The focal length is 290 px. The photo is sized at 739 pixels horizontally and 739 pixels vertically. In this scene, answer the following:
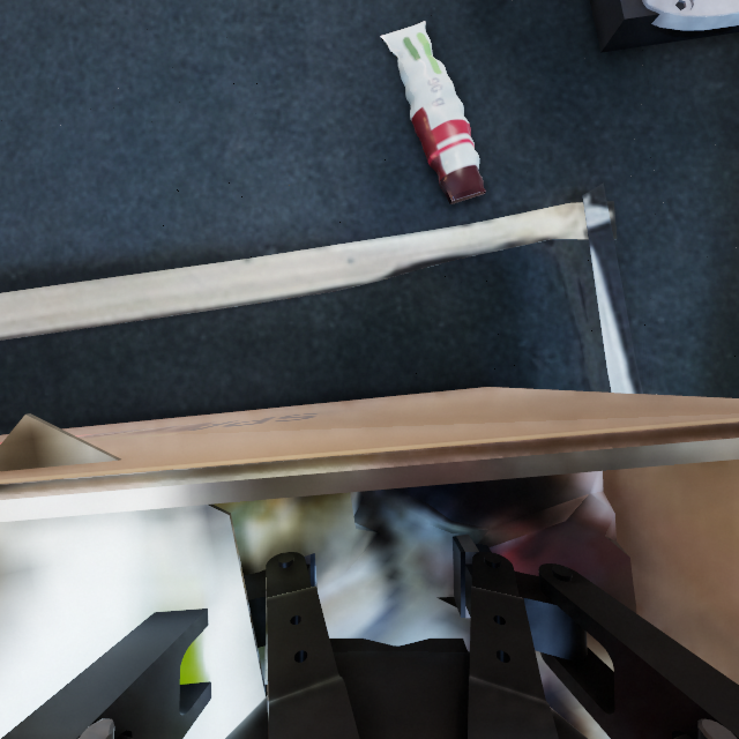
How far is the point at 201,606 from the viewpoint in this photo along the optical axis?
7.4 cm

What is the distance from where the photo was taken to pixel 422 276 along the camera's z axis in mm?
245

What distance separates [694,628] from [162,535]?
0.546 ft

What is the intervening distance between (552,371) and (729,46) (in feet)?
1.082

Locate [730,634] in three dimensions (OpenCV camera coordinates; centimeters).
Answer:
(10.7, 7.9, 8.7)

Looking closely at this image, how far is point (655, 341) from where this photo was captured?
0.802 ft

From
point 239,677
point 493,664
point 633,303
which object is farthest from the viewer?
point 633,303

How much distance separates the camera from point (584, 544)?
110mm

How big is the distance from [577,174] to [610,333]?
13.8cm

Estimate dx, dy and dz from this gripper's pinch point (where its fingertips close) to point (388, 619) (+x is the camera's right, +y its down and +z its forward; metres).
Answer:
(0.000, 0.013, -0.031)

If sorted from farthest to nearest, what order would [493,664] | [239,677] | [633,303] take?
[633,303] → [239,677] → [493,664]

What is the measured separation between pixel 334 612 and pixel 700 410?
0.124 metres

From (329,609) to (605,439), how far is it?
10.3 cm

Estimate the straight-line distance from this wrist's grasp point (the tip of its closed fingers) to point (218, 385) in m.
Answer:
0.178

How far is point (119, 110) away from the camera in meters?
0.249

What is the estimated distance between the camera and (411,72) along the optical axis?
9.53 inches

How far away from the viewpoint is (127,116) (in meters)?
0.248

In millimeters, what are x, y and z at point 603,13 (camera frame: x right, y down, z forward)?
(198, -302, 248)

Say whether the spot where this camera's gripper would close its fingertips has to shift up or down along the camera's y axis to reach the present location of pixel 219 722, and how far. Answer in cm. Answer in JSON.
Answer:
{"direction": "down", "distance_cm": 1.7}

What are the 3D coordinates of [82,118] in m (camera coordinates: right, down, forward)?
(-0.243, -0.213, 0.248)

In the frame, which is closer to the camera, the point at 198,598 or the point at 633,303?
the point at 198,598

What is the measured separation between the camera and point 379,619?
0.333ft

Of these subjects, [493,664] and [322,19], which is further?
[322,19]

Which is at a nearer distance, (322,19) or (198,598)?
(198,598)

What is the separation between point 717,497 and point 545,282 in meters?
0.198

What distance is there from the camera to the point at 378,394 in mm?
240

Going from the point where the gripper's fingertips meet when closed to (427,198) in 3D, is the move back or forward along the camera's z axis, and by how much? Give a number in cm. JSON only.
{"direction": "forward", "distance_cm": 11.5}
